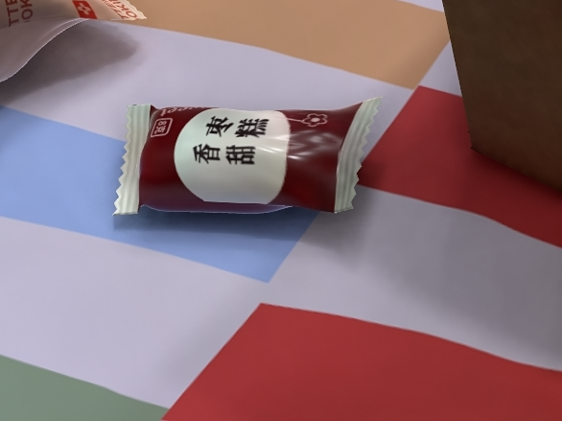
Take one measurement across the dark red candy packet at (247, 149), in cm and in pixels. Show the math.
True size ≈ 2.3 cm
Opposite edges: (246, 111), (250, 213)
Size in the image = sqrt((250 - 246)^2 + (213 - 111)^2) = 102 px
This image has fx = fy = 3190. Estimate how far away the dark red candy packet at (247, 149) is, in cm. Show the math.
Depth = focal length * true size / size in the image = 3190 * 2.3 / 102 = 71.9 cm
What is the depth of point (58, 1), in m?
0.76
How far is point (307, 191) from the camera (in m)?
0.71
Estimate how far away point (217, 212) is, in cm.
72.4
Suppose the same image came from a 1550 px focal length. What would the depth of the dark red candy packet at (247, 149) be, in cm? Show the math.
Depth = focal length * true size / size in the image = 1550 * 2.3 / 102 = 35.0 cm
